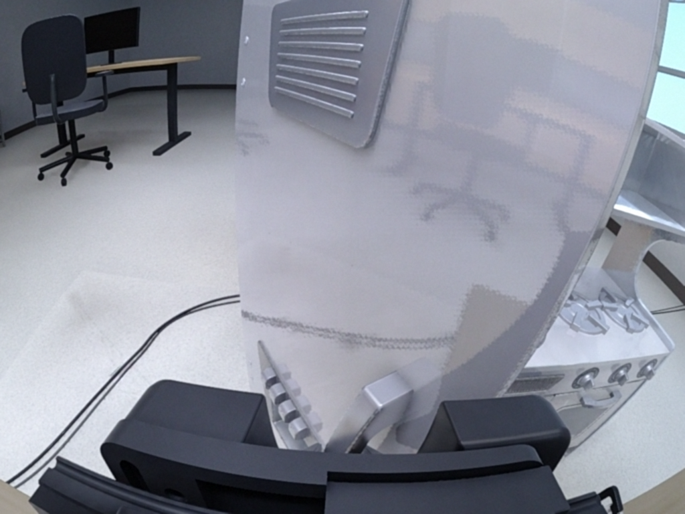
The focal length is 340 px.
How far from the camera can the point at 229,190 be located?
6.044 feet

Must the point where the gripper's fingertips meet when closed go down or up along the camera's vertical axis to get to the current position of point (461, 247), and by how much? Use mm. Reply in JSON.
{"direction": "up", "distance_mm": 93}

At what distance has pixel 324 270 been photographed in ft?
0.514

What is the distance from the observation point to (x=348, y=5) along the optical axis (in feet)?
0.316

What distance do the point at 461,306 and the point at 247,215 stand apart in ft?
0.633

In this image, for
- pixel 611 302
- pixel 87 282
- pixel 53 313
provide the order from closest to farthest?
pixel 611 302
pixel 53 313
pixel 87 282

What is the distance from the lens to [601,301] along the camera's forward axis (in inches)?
21.04

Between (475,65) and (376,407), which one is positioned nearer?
(475,65)

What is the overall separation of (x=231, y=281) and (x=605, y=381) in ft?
3.776

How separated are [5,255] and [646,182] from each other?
234.9 centimetres

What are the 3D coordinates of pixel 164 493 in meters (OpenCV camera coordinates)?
(-0.024, 0.033, 0.035)

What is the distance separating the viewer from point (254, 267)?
25.6 cm

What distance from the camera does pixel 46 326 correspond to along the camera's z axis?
0.830 metres

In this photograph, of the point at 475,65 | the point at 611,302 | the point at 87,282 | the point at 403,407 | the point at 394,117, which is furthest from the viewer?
the point at 87,282

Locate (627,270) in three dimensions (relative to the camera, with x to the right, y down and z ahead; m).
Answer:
(0.656, 0.030, 0.592)

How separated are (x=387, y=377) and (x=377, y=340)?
0.016 meters

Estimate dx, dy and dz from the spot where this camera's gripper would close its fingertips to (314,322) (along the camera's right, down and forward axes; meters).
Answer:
(-0.014, -0.055, 0.039)

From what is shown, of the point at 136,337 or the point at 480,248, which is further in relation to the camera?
the point at 136,337

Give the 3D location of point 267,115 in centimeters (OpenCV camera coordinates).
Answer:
(-4.2, -8.0, 17.8)

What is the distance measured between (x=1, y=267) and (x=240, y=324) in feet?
4.062

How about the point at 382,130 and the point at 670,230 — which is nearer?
the point at 382,130

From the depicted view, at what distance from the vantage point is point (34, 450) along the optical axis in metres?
0.505

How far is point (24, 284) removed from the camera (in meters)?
0.954

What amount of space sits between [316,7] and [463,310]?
12.6 centimetres

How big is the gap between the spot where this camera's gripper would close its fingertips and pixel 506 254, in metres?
0.119

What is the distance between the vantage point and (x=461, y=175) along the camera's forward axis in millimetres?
81

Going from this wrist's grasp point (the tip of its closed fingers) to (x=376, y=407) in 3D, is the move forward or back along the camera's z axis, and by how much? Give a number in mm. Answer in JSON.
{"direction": "back", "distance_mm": 31}
